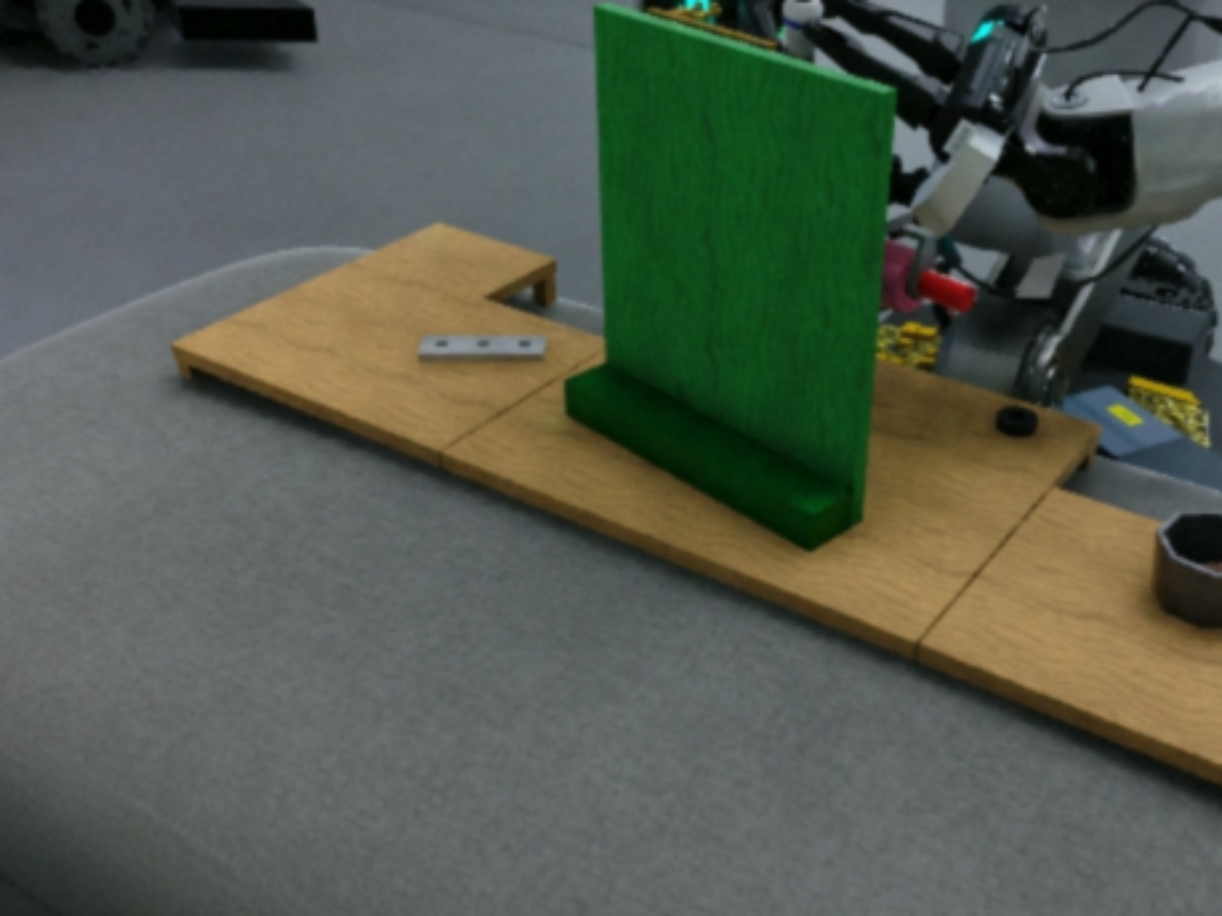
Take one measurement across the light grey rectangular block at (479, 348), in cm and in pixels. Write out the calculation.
True span ≈ 7.9 cm
Edges: (417, 348), (545, 348)
Span in pixels = 545 − 417 = 128 px
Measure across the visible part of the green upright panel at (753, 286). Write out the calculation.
True span ≈ 24.1 cm
Edges: (736, 510), (773, 37)
Span in pixels = √((773 − 736)² + (510 − 37)²) = 474 px
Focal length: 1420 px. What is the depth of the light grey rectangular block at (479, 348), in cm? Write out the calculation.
Depth = focal length × true span ÷ span in pixels = 1420 × 7.9 ÷ 128 = 87.6 cm
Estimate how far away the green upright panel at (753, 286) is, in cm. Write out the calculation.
Depth = focal length × true span ÷ span in pixels = 1420 × 24.1 ÷ 474 = 72.2 cm
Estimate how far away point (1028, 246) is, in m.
1.053
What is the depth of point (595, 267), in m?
1.911
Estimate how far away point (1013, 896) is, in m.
0.573
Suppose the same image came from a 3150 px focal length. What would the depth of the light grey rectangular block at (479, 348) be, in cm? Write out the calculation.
Depth = focal length × true span ÷ span in pixels = 3150 × 7.9 ÷ 128 = 194.4 cm
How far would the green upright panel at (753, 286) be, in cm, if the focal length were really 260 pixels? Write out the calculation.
Depth = focal length × true span ÷ span in pixels = 260 × 24.1 ÷ 474 = 13.2 cm
